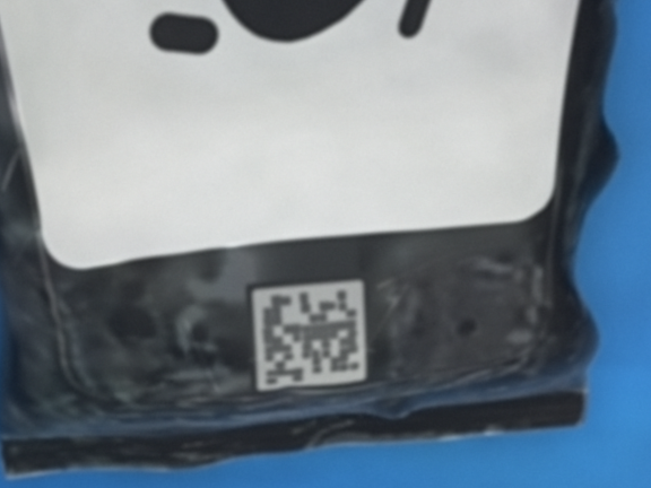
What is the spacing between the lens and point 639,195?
0.462ft

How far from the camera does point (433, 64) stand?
0.100 m

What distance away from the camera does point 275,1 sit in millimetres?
94

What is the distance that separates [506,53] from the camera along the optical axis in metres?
0.099

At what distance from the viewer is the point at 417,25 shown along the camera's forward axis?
0.097 metres

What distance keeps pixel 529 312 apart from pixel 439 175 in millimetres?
22

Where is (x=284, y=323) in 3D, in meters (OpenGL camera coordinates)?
(-0.005, -0.009, -0.111)

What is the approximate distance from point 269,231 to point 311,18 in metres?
0.024

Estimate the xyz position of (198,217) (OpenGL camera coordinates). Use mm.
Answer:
(-14, 3, -106)

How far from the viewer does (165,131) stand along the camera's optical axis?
0.329 feet

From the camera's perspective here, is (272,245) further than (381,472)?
No

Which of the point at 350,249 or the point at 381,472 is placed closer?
the point at 350,249

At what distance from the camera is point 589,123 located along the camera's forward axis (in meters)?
0.106

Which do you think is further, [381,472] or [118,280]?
[381,472]

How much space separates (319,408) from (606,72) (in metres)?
0.053

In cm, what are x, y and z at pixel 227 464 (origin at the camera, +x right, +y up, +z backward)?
(-1.7, -3.8, -16.4)

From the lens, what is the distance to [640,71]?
13.2cm

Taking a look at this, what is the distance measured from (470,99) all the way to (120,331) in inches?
1.87

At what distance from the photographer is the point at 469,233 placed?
0.357ft

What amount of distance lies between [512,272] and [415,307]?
0.012 metres
